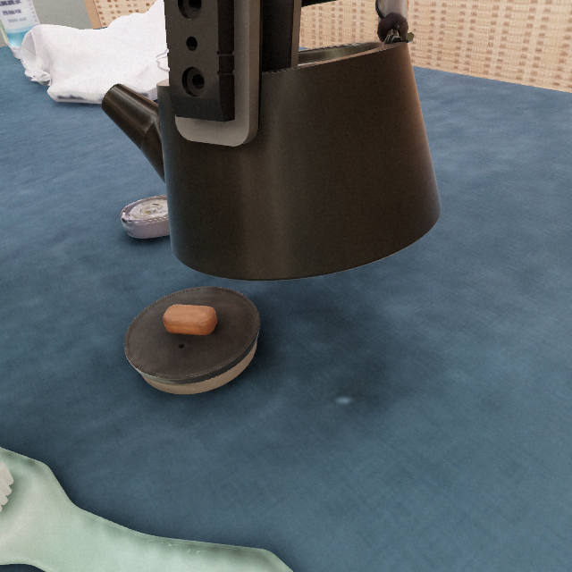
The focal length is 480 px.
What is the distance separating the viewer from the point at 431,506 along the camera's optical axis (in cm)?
14.9

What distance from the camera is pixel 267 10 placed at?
0.13 meters

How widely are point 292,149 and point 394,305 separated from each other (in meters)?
0.12

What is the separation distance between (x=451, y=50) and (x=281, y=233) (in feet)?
2.90

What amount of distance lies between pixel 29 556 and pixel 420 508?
0.12 metres

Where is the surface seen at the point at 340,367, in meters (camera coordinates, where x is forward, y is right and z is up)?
(0.198, 0.022, -0.034)

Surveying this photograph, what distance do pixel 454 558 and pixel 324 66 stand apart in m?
0.14

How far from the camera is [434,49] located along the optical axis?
885 mm

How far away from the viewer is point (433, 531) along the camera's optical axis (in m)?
0.14

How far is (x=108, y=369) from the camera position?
0.21m

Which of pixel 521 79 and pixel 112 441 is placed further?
pixel 521 79

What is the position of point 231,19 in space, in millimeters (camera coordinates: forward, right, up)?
(108, -12, 60)

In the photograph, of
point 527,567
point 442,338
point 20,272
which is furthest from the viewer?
point 20,272

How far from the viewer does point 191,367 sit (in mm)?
188

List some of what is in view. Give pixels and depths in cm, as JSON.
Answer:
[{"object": "kettle lid", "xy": [172, 340], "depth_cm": 19.9}, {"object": "black kettle", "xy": [254, 206], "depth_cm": 13.0}]

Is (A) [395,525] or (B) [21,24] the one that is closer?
(A) [395,525]

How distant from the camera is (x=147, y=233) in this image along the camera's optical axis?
0.953 ft

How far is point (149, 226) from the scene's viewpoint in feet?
0.94
